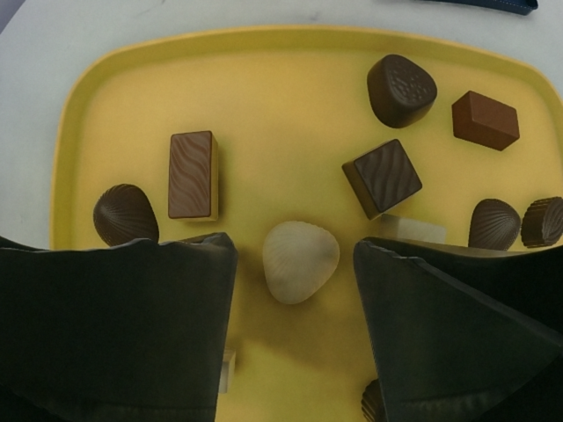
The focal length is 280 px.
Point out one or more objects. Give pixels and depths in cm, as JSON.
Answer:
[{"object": "brown rectangular chocolate", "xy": [472, 120], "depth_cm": 10.6}, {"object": "white pointed chocolate", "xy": [317, 250], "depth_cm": 10.4}, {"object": "dark rounded triangular chocolate", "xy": [407, 85], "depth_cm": 10.6}, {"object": "dark square chocolate", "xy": [388, 177], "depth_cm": 10.7}]

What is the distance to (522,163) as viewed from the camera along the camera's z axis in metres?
0.122

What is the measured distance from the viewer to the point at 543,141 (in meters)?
0.123

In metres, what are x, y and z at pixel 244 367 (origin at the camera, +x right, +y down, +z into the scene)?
(-0.017, 0.071, 0.115)

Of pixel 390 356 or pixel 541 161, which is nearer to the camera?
pixel 390 356

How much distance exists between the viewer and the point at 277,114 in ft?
0.406

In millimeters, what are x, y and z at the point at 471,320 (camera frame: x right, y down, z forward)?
(29, 17, 35)

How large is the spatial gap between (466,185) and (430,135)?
31 mm

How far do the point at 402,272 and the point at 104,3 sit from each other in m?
0.235

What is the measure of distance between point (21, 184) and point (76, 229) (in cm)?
6.4

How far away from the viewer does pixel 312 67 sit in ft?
0.413

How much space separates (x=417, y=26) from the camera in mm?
132

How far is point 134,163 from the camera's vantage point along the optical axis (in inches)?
4.82

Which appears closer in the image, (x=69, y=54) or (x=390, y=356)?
(x=390, y=356)

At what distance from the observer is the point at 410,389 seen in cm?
5.1

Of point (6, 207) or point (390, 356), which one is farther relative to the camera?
point (6, 207)

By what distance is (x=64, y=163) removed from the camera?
0.114 metres

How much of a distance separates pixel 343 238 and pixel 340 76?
7.7 centimetres
